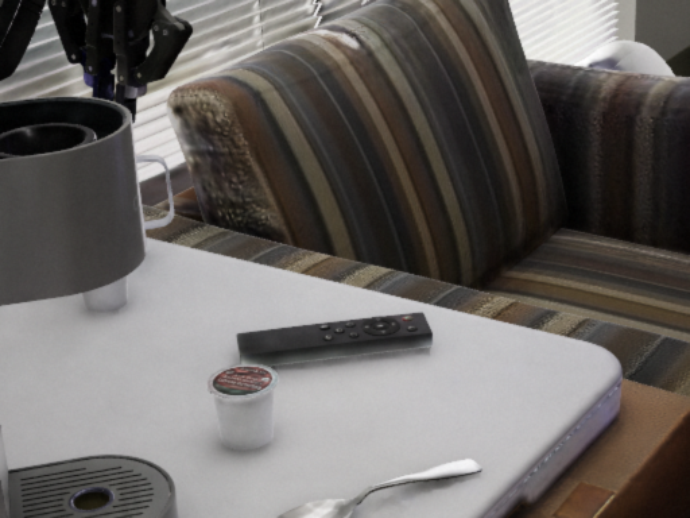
**Work out how far the white mug at <140, 158> is from the camera's viewpoint.
1: 82.3 cm 2: 131.9 cm 3: 51.3 cm**
2

**What depth does the camera see the black remote control at <330, 335> at?
1: 114.6 cm 2: 78.2 cm 3: 36.4 cm 4: 53.3 cm**
1

**Which is nearest the camera out of the surface at <73, 391> and the silver spoon at <309, 511>?
1: the surface at <73, 391> 2: the silver spoon at <309, 511>**
2

**How far does the camera sit from the surface at <227, 402>?
1: 363.0 cm 2: 101.2 cm 3: 191.7 cm**
2

**Could you tell me how far apart the silver spoon at <309, 511> and the white mug at <140, 158> really are?
1: 163.1 cm 2: 301.7 cm 3: 88.1 cm 4: 47.6 cm**
4

